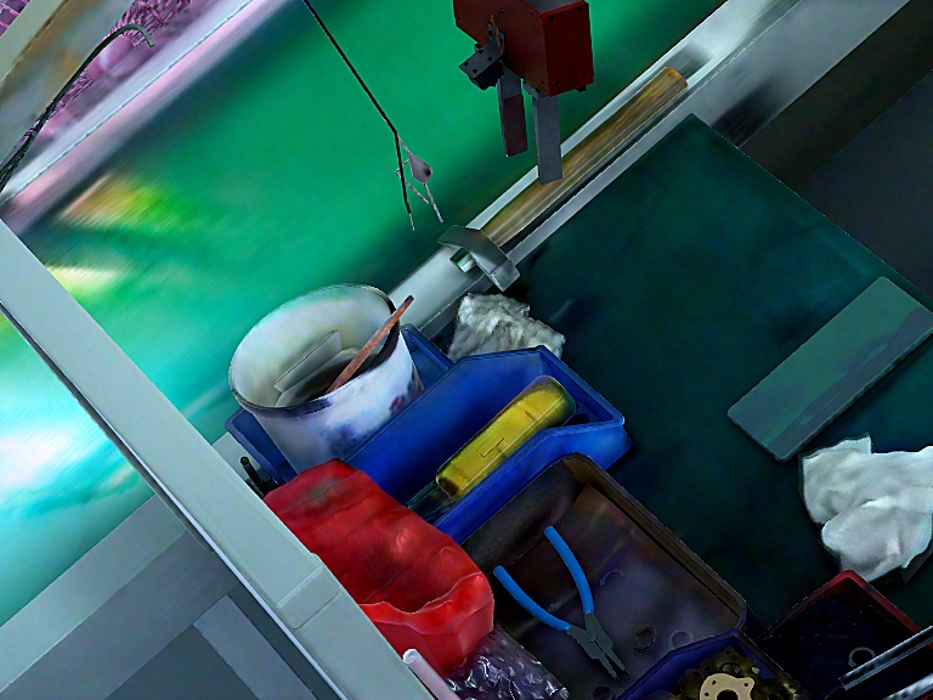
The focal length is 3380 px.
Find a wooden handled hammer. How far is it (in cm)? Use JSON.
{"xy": [478, 243], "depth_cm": 286.3}
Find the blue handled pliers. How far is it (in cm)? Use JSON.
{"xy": [593, 642], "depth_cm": 253.6}
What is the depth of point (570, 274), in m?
2.845
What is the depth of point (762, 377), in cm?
267.9
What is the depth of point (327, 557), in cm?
259.4
